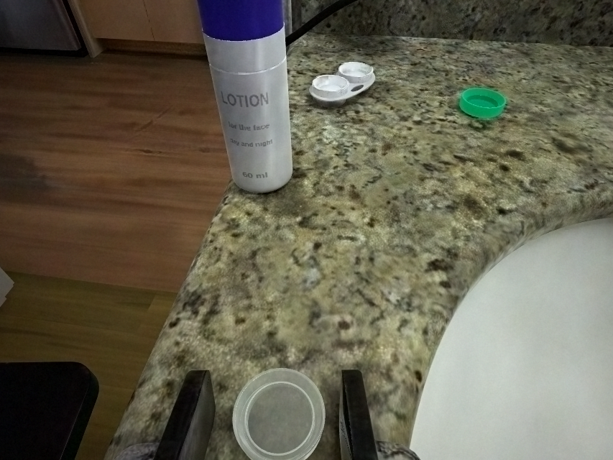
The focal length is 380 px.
I need to know which is nearer the camera, the white bottle near (x=256, y=113) or the power cord near (x=299, y=32).
The white bottle
Where along the depth axis is the spot at (x=238, y=299), counting from the camera? Roughly is fine.
17 centimeters
Estimate the camera's range to the spot at (x=324, y=318). Roughly is fine.
16 centimeters
Depth reading at the spot at (x=309, y=111)? Roughly is fine.
29 centimeters
The spot at (x=267, y=82) vs the spot at (x=512, y=405): is the first one farther from the camera?
No
Can you tell if the spot at (x=173, y=238) is more than 100 centimeters away from the camera?
Yes
What's the depth of the spot at (x=272, y=95) in this frame? Roughly is fine.
18 centimeters
